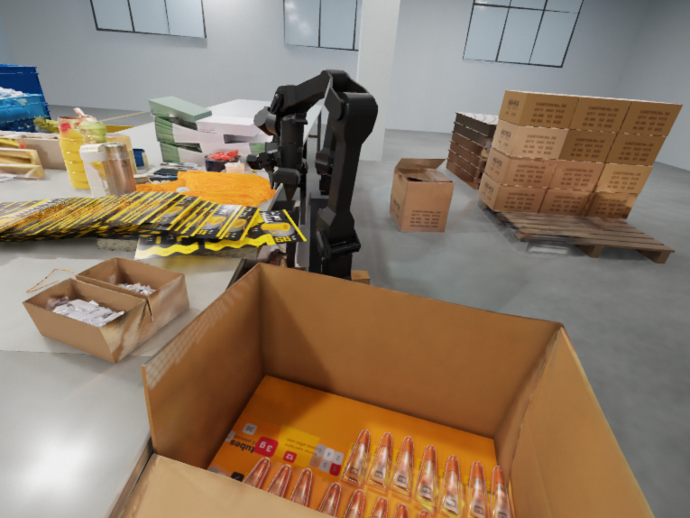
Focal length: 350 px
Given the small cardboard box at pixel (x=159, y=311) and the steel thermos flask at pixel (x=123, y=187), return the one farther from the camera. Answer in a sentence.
Of the small cardboard box at pixel (x=159, y=311) and the steel thermos flask at pixel (x=123, y=187), the one with the larger depth is the steel thermos flask.
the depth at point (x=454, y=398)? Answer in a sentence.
The range from the camera to point (x=454, y=398) is 647 millimetres.
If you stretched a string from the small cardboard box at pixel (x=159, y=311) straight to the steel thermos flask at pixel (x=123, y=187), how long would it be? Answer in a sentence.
The small cardboard box at pixel (x=159, y=311) and the steel thermos flask at pixel (x=123, y=187) are 708 millimetres apart.
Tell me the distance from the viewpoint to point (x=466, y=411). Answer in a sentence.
The range from the camera to point (x=466, y=411) is 653 millimetres.
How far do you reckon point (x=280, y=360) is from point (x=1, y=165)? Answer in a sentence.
Point (x=1, y=165) lies at a distance from point (x=280, y=360) of about 1360 millimetres.
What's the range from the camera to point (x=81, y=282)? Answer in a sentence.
The camera is separated from point (x=81, y=282) by 613 millimetres.
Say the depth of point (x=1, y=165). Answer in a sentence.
By my estimate, point (x=1, y=165) is 1262 millimetres from the camera.
